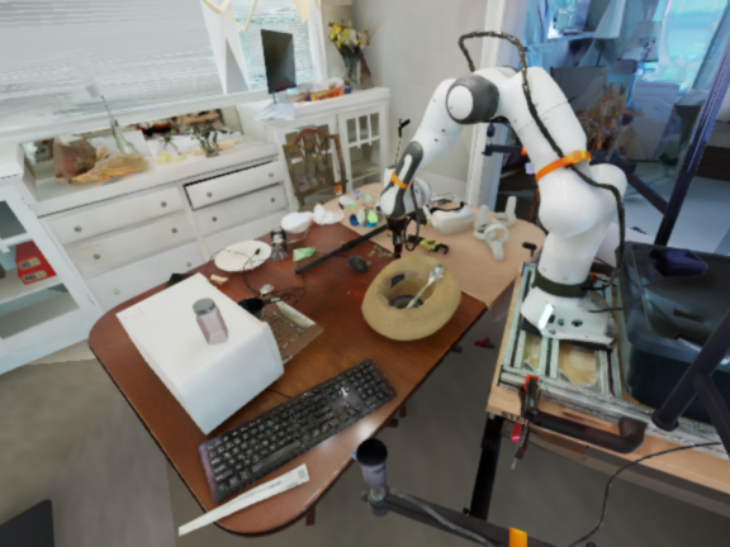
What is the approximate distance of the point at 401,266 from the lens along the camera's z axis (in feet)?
3.834

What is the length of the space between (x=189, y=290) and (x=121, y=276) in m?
1.653

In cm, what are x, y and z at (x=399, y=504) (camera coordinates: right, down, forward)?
(4.1, 26.7, 41.0)

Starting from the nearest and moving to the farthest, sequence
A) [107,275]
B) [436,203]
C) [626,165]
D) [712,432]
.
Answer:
[712,432], [626,165], [436,203], [107,275]

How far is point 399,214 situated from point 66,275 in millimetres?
2072

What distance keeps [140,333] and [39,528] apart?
1265 millimetres

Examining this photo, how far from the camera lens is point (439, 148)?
95.2cm

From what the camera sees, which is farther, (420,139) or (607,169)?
(420,139)

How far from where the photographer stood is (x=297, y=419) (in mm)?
849

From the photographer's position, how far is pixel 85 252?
82.41 inches

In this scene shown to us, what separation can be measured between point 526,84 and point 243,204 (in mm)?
2214

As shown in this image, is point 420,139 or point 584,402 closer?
point 584,402

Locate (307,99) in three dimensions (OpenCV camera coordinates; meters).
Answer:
(-0.404, -1.241, 2.543)

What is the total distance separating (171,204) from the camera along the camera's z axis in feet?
7.395

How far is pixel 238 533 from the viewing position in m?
0.690

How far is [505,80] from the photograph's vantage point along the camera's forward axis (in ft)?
2.499

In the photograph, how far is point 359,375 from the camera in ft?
3.064
